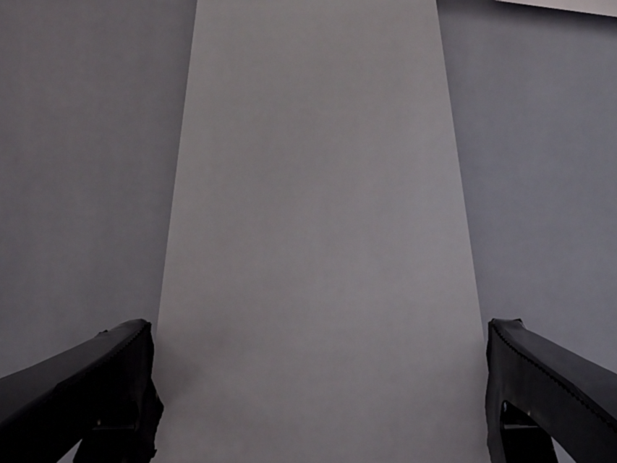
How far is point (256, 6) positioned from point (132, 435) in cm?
6.2

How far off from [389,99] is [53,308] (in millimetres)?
111

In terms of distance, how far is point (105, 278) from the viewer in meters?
0.17

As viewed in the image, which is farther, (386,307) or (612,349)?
(612,349)

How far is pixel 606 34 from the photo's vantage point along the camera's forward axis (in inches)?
5.47

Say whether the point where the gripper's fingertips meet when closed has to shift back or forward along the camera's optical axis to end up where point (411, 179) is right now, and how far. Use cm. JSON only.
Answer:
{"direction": "back", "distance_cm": 1.8}

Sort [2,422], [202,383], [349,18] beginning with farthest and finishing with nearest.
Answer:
[202,383] → [349,18] → [2,422]

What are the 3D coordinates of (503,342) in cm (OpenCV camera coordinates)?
(2.8, 1.6, 10.0)

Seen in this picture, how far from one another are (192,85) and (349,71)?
2.0 cm

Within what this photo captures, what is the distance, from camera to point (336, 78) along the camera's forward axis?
0.09 metres

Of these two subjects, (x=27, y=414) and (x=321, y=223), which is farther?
(x=321, y=223)

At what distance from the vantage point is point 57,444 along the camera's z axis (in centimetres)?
7.7

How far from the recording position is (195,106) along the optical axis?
9.3cm

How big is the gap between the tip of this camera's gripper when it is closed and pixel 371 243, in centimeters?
2.4

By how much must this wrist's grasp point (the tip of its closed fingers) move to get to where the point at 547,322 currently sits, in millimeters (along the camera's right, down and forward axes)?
(56, 2, 55)

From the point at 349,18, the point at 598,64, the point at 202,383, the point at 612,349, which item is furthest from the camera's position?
the point at 612,349

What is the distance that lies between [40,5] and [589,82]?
11.1cm

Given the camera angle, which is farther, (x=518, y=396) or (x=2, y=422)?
(x=518, y=396)

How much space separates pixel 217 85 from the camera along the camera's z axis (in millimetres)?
91

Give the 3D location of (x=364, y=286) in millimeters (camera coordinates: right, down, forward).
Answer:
(8, 8, 104)

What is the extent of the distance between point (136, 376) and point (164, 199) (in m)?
0.06

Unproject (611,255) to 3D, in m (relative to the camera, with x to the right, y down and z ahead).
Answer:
(0.070, 0.006, 0.161)

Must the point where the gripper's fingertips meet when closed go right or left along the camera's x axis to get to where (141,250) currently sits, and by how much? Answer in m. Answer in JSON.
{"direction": "left", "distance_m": 0.040}

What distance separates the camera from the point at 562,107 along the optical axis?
0.15 metres

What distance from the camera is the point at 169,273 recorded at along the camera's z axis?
4.07 inches

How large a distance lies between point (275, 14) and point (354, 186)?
0.082ft

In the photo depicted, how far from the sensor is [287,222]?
0.10 metres
